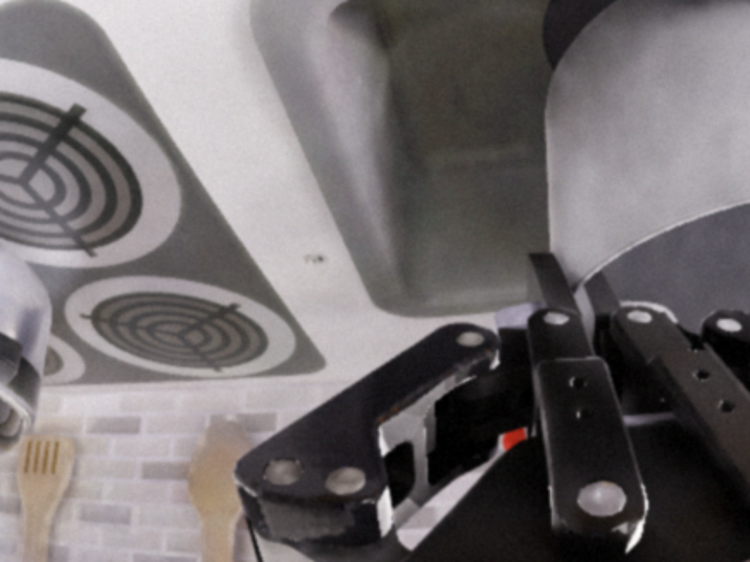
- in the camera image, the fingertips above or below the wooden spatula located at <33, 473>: above
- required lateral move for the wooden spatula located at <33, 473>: left
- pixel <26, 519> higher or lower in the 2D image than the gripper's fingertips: lower
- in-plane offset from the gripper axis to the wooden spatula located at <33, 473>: left: 291 millimeters; down: 175 millimeters
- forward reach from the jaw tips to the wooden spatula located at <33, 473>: 111 millimeters
